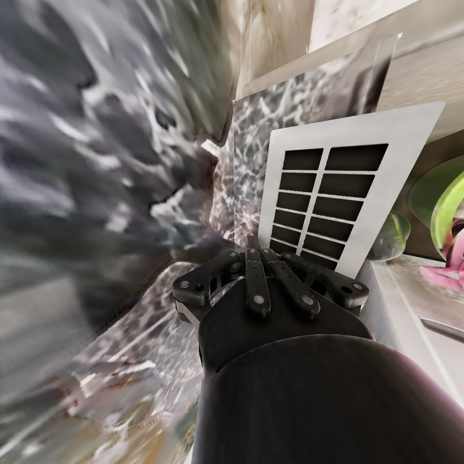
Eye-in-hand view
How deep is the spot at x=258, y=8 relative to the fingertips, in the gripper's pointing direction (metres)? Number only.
0.051
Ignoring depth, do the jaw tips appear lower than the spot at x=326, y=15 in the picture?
yes
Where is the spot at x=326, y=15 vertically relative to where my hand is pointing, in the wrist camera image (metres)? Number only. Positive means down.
-0.296
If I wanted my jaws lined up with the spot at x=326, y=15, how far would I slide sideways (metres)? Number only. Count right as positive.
0.117
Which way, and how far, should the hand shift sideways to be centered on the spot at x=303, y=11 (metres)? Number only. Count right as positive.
0.076
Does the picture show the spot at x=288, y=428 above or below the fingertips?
below
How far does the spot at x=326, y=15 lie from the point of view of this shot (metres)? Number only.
0.196
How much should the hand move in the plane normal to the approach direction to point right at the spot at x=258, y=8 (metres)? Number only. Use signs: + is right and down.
[0.003, -0.229]
